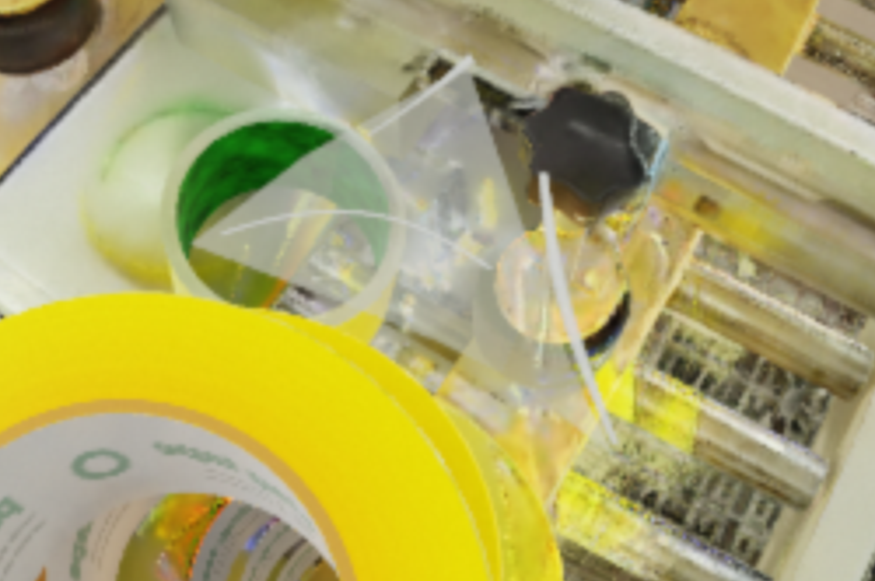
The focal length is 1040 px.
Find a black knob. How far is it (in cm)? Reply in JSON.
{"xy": [586, 176], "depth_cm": 30.9}
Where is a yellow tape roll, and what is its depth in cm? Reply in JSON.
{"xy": [22, 393], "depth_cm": 16.7}
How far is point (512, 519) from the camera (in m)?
0.265
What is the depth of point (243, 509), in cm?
28.2
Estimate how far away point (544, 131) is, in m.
0.318
